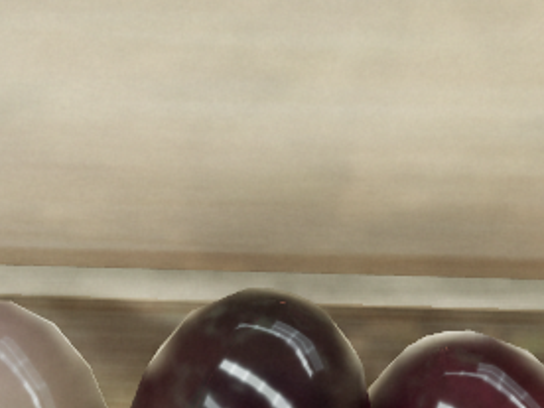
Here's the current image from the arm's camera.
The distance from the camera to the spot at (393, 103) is 6.6 cm.
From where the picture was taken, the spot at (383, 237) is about 8.5 cm away.
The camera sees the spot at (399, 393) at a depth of 8.1 cm.
